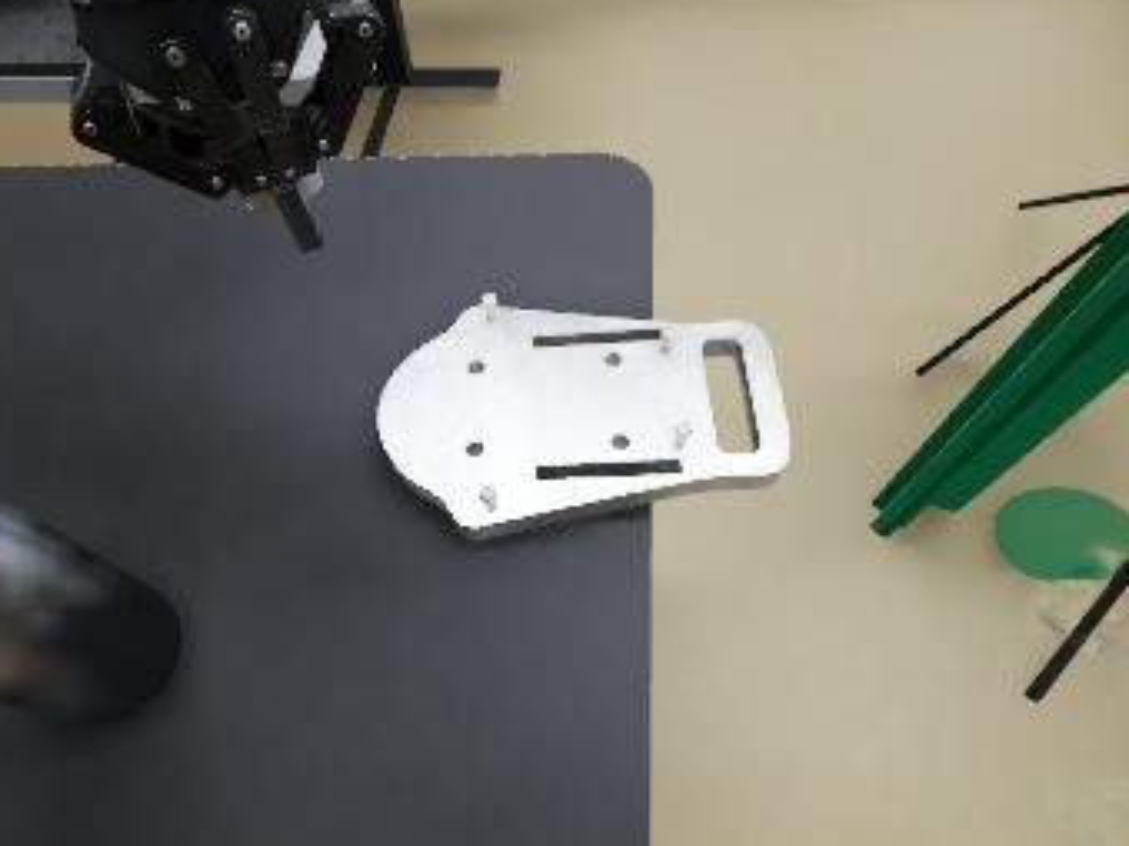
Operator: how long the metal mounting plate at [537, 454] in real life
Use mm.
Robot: 282 mm
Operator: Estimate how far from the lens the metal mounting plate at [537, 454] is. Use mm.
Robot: 475 mm
